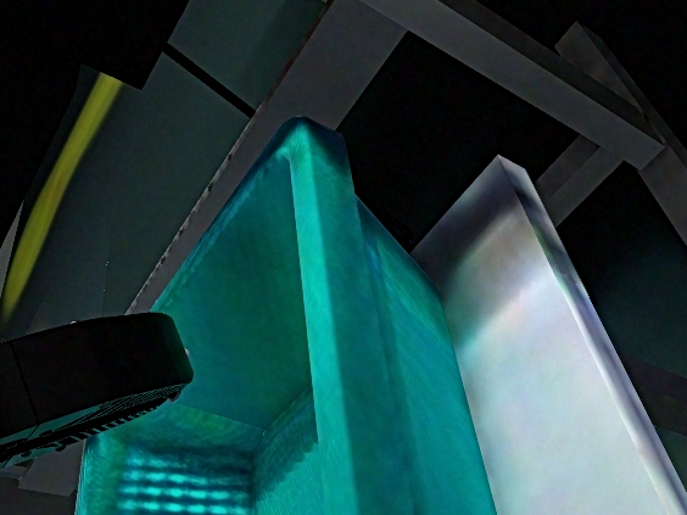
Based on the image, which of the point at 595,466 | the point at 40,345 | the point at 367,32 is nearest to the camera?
the point at 40,345

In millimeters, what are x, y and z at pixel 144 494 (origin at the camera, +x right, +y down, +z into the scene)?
(-123, 147, 480)

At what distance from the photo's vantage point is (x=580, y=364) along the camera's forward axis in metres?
0.311

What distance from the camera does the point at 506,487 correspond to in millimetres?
322

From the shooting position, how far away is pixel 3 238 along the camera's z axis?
66.3cm

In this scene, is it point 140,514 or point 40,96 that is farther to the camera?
point 40,96

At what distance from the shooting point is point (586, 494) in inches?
11.27

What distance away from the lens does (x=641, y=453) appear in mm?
275

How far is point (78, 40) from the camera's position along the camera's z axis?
63.2cm

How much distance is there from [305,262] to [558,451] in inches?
5.01

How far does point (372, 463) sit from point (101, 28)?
0.634 metres

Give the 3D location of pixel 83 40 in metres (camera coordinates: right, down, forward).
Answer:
(-0.208, -0.173, 0.636)

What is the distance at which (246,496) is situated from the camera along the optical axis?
0.502 meters

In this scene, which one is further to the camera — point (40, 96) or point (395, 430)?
point (40, 96)

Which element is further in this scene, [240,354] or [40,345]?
[240,354]

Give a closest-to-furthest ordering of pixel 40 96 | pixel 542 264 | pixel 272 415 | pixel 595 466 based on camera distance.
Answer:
pixel 595 466, pixel 542 264, pixel 272 415, pixel 40 96

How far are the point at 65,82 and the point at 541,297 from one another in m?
0.406

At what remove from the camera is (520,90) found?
762 mm

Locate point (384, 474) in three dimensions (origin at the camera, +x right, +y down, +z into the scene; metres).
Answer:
(0.013, 0.070, 0.247)

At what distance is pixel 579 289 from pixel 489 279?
0.157 ft

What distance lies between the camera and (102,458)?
19.22 inches

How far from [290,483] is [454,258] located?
174 millimetres

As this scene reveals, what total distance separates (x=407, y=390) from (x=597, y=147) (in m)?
0.621
